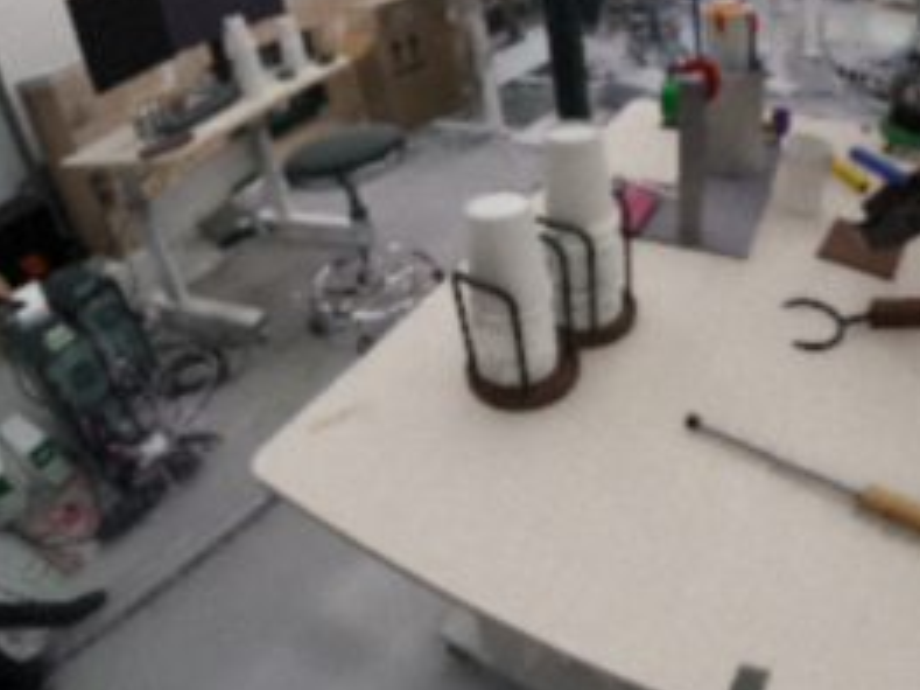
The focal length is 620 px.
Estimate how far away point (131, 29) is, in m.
1.632
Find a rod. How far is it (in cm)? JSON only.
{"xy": [911, 509], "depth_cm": 29.8}
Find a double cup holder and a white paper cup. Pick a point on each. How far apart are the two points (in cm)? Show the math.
Double cup holder: at (498, 394), depth ≈ 53.3 cm
White paper cup: at (519, 257), depth ≈ 47.4 cm
Offset across the image ≈ 12.1 cm
Depth offset = 53.3 − 47.4 = 5.9 cm
Total distance = √(offset across the image² + depth offset²) = √(12.1² + 5.9²) = 13.5 cm
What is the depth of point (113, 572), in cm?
113.9
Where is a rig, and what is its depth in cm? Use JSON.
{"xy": [694, 211], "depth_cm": 64.8}
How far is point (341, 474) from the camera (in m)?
0.505
